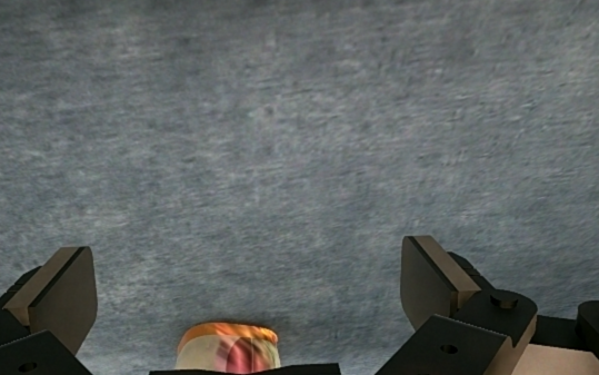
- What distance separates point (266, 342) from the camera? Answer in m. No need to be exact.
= 0.34
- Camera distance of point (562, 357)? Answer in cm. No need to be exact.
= 10
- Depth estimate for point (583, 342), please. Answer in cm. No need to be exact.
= 10
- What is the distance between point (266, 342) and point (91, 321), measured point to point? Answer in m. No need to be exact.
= 0.21
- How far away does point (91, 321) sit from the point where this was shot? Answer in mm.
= 140
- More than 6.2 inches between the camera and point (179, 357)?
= yes
